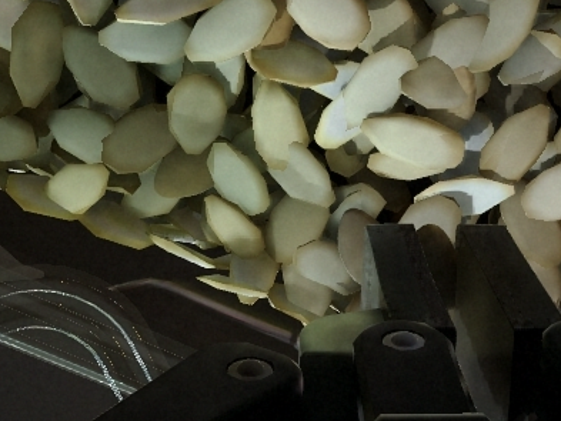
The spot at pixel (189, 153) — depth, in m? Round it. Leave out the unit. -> 0.20
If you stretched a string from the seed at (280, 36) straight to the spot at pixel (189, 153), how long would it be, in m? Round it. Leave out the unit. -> 0.03
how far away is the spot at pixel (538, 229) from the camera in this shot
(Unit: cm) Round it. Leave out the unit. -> 21
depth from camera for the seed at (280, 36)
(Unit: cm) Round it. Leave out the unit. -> 20
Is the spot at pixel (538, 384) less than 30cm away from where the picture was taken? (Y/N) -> Y.
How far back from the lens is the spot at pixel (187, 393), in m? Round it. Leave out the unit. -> 0.11
